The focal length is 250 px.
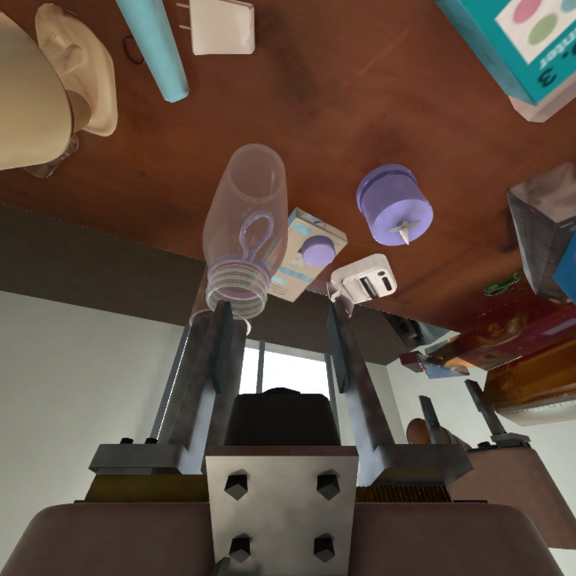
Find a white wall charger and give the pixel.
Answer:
(215,15)

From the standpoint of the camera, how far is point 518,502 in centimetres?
30.4

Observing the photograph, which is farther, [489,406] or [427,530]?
[489,406]

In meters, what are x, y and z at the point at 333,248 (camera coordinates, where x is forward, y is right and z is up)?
(0.365, 0.066, 0.062)

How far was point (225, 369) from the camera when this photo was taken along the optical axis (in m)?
0.130

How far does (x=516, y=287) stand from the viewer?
1.645 ft

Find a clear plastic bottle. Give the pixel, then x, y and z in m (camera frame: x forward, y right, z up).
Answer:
[241, 235], at (0.162, -0.031, 0.037)

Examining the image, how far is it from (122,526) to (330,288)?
39.8 cm

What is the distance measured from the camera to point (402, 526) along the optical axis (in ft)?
0.219

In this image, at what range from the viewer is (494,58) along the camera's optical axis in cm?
21.0

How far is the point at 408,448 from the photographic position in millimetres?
83

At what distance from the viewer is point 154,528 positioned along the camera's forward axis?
64 mm

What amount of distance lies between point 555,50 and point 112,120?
42.2cm

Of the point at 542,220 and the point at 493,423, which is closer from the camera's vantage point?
the point at 542,220

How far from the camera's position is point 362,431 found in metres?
0.099

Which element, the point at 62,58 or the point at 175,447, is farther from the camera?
the point at 62,58

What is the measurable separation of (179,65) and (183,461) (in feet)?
0.959

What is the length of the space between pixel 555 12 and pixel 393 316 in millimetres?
714

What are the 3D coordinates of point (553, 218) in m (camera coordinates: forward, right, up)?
(0.288, 0.299, 0.082)
